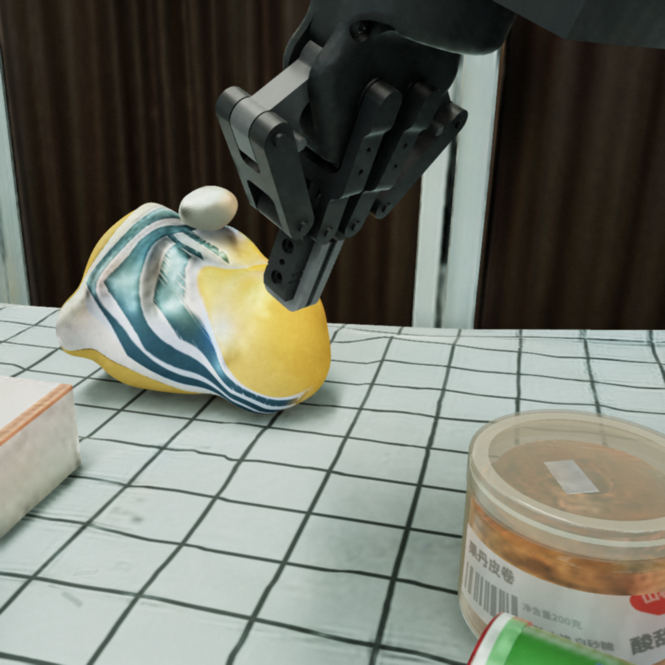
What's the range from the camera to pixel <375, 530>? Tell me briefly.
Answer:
Looks like 32.7 cm.
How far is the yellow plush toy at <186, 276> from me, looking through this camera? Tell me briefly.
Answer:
Around 40.9 cm.
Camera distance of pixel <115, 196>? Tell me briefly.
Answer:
Somewhere near 72.6 cm.
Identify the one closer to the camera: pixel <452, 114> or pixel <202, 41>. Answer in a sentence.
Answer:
Pixel <452, 114> is closer.
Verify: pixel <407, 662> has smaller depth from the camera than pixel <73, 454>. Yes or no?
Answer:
yes
